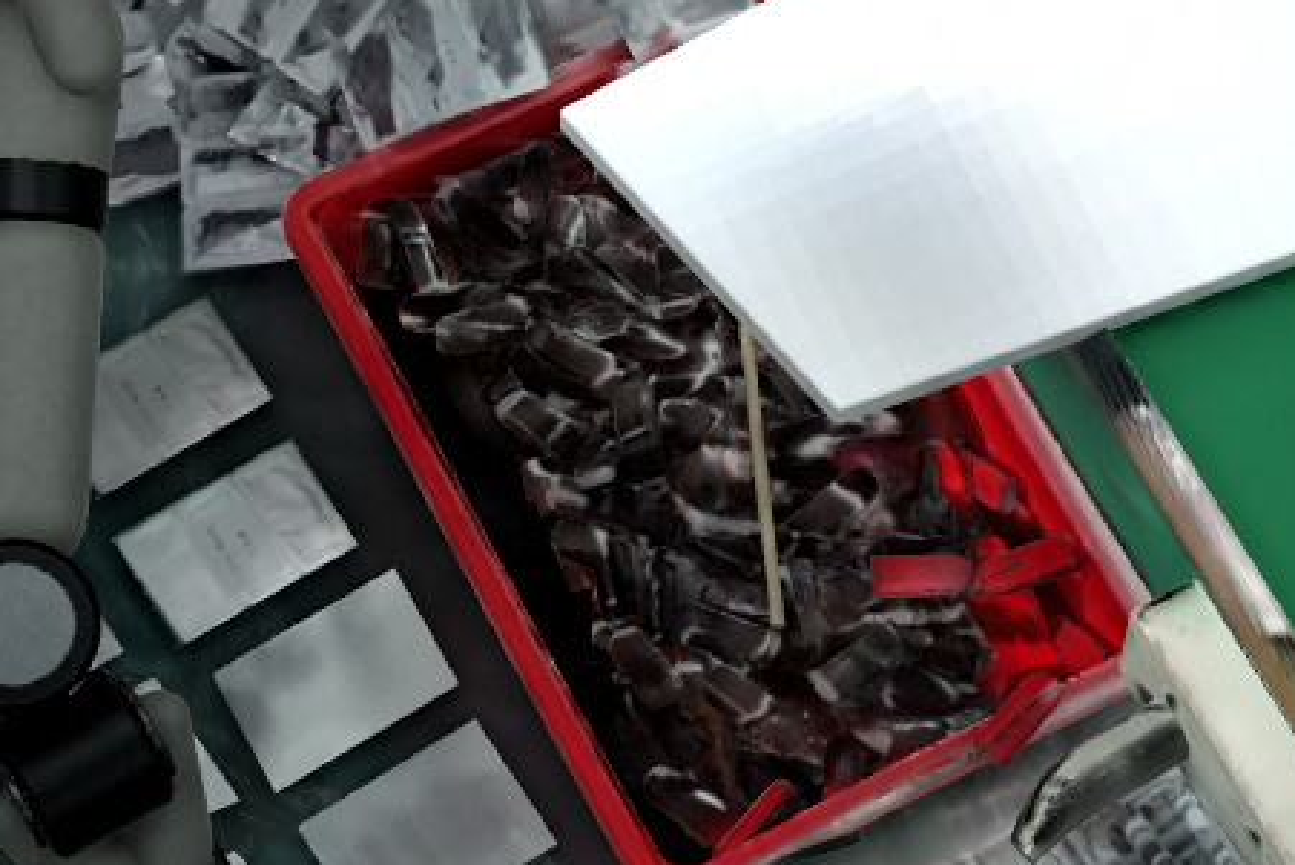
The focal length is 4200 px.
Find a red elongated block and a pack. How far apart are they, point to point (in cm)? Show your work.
Red elongated block: pixel (943, 579), depth ~ 180.9 cm
Pack: pixel (256, 188), depth ~ 189.3 cm
Gap in the image plane ~ 35.3 cm
Depth gap = 189.3 - 180.9 = 8.4 cm
Straight-line distance = sqrt(gap in the image plane**2 + depth gap**2) = sqrt(35.3**2 + 8.4**2) = 36.3 cm
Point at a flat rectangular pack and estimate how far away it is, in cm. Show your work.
Location: (317, 696)
Edges: (244, 732), (427, 627)
Size in the image = sqrt((427 - 244)**2 + (732 - 627)**2) = 211 px
Physical size ~ 9.1 cm
Distance = focal length * physical size / size in the image = 4200 * 9.1 / 211 = 181.1 cm
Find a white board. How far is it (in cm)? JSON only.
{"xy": [1264, 81], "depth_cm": 136.5}
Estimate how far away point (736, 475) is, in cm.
182.5
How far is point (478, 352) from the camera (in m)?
1.883
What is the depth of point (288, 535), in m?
1.836
